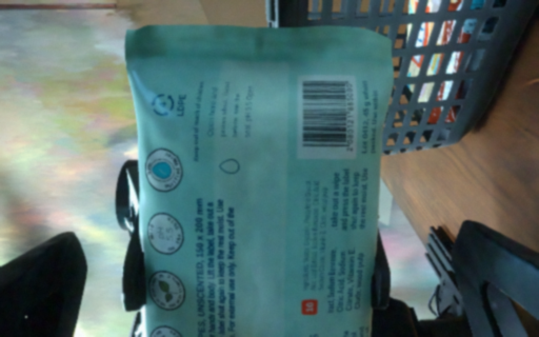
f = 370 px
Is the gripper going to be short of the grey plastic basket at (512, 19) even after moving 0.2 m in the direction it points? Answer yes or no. yes
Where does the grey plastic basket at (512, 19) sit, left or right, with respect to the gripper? right
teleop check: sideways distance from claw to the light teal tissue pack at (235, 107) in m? left by 0.008
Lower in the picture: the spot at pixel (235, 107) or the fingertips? the fingertips
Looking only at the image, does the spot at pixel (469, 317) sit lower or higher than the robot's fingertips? lower
